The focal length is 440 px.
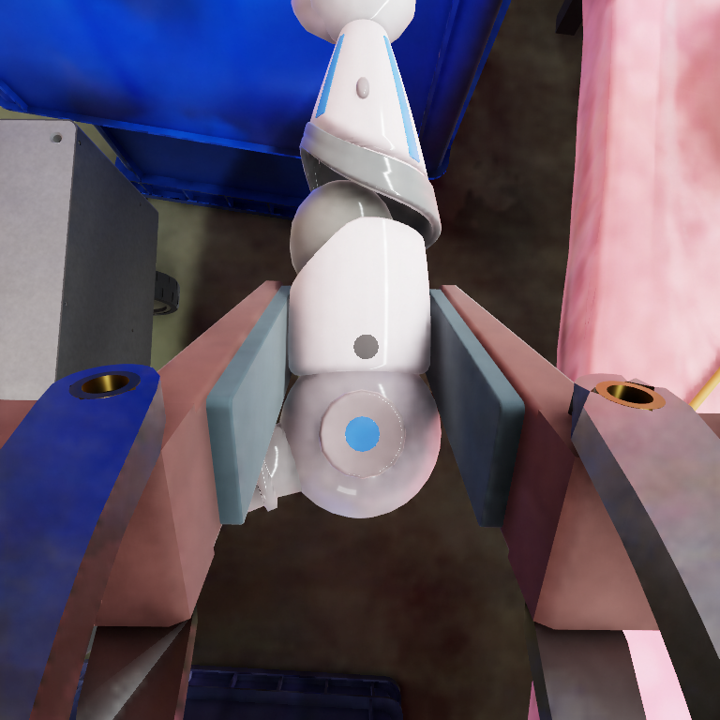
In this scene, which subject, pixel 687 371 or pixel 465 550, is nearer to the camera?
pixel 687 371

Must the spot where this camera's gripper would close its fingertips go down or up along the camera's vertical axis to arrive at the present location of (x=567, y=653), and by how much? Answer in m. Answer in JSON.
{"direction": "down", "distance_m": 0.040}

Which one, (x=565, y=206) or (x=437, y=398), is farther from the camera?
(x=565, y=206)

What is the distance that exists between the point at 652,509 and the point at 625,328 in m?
0.145

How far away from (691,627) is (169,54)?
0.559 metres

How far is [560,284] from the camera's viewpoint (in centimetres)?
85.6

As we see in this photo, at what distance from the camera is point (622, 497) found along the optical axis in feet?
0.102

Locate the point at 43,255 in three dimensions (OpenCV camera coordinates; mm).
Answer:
(-311, -103, 433)

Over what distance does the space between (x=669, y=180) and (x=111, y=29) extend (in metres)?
0.497

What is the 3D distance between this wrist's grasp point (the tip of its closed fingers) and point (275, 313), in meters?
0.030

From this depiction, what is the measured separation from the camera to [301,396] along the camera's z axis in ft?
0.282

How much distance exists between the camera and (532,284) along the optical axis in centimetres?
85.5

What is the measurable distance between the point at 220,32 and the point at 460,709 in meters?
1.006

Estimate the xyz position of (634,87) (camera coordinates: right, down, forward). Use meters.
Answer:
(0.102, -0.101, 0.164)

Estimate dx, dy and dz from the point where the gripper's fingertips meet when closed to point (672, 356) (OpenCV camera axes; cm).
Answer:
(10.7, 0.7, 4.1)

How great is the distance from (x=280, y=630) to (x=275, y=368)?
0.837 metres

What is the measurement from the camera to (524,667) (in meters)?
0.763

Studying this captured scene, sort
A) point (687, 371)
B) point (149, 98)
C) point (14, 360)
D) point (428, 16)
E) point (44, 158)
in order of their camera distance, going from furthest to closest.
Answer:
point (149, 98) → point (44, 158) → point (14, 360) → point (428, 16) → point (687, 371)

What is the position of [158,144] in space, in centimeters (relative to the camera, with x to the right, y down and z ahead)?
(-32.6, -34.9, 71.4)

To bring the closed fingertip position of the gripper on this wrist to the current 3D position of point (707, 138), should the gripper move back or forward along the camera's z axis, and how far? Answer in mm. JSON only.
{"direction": "forward", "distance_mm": 52}

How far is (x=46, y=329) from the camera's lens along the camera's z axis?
0.424m

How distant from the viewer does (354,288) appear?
3.37 inches

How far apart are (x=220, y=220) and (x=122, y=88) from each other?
0.368 meters

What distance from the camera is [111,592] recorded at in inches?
1.79

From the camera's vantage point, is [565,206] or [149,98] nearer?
[149,98]

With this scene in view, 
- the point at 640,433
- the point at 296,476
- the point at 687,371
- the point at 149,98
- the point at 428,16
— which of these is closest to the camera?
the point at 640,433

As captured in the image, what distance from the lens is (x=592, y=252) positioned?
16.1 centimetres
